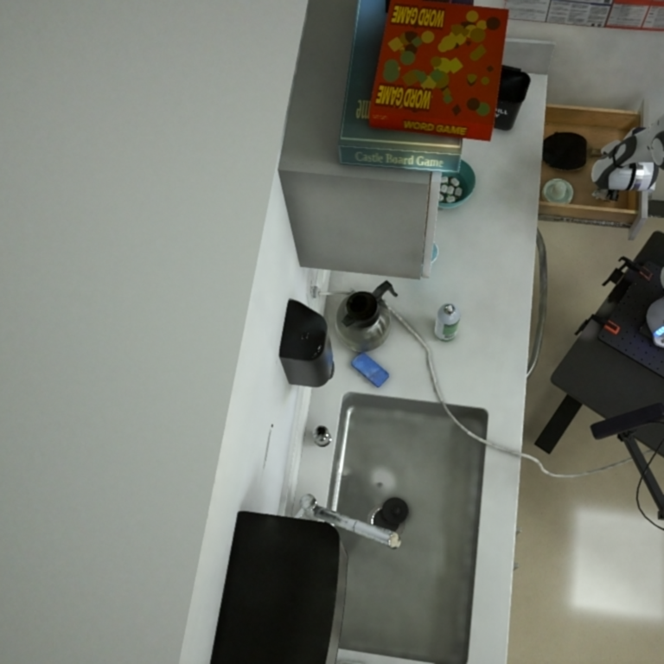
**Question:** Is the steel carafe seen at (356, 329) nearer the camera than the red game box seen at (457, 92), or is it the reverse?
**Answer:** the red game box

**Question:** Is point (451, 519) nearer the camera than the black ping pong paddle seen at (569, 153), or is it the reverse?
**Answer:** point (451, 519)

**Question:** Is the teal bowl seen at (468, 188) nearer the camera than point (290, 537), or is it the reverse?
**Answer:** point (290, 537)

**Question:** Is point (565, 20) nearer the camera than point (583, 443), or is it the reverse?
**Answer:** point (565, 20)

**Question:** Is point (360, 551) nearer the camera than point (625, 642), or is it the reverse?
**Answer:** point (360, 551)

**Question:** From the camera's point of view, is point (602, 180) more than 4.9 ft away?
**Answer:** yes

**Question:** Estimate, in the real 3D scene, the distance from the teal bowl seen at (468, 188) to the red game box seen at (457, 92). (Unit: feet)
**Answer:** 3.7 ft

**Question:** What is the true 3D distance from the black ping pong paddle seen at (569, 153) to the steel carafe seen at (356, 329)? (Unit: feet)
**Answer:** 3.5 ft

